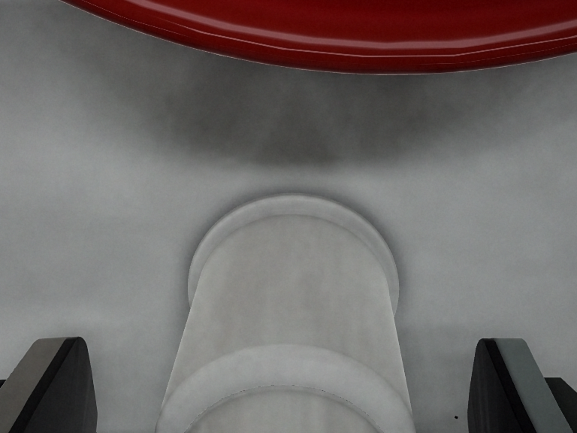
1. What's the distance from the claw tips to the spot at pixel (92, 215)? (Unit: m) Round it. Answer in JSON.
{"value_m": 0.05}
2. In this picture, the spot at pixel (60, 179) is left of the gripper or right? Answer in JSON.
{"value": "left"}
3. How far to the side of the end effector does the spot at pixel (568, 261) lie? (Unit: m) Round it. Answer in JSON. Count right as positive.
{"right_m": 0.06}
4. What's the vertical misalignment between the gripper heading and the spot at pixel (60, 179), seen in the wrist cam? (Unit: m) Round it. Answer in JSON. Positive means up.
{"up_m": 0.02}
